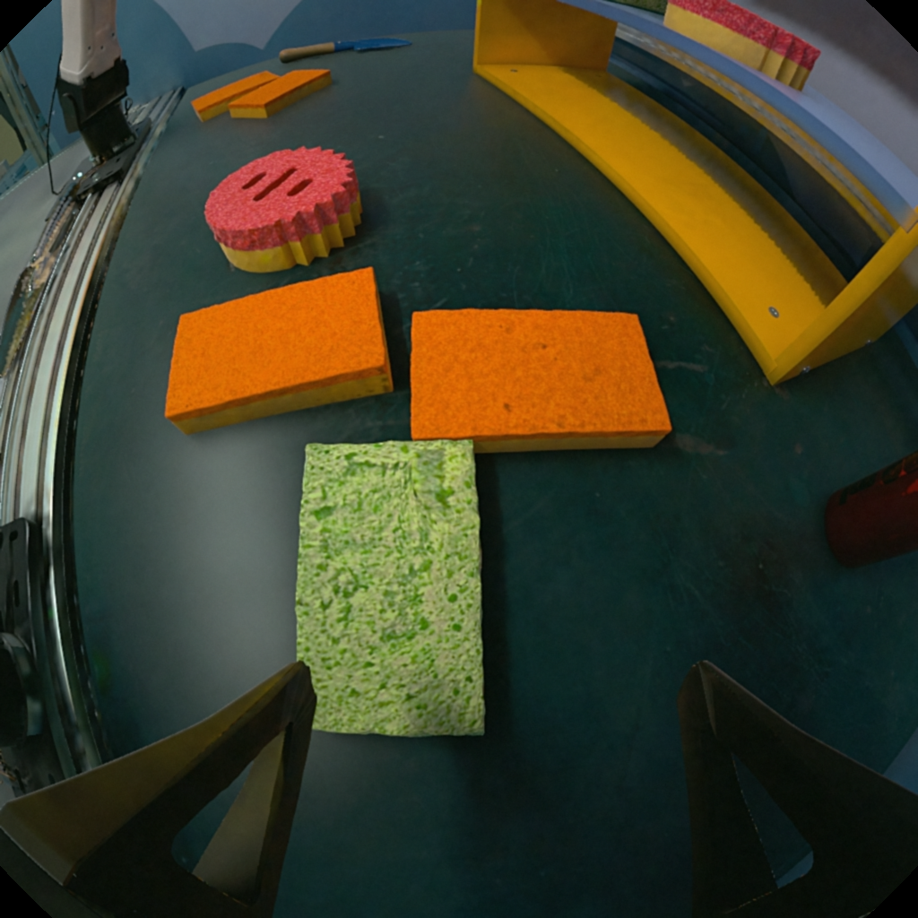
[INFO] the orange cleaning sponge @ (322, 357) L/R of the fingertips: Left.
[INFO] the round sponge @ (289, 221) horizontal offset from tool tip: Left: 5 inches.
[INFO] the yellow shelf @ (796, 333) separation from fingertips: 11 inches.
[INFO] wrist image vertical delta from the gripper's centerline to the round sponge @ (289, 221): Up: 6 inches.
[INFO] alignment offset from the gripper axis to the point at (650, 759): Right: 3 inches; down: 3 inches.
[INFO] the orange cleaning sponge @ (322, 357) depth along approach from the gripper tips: 5 inches.
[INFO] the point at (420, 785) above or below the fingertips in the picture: Below.
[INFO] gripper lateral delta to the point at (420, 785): Left: 1 inch.
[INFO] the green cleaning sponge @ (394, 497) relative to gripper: Left: 2 inches; up: 1 inch; forward: 3 inches.
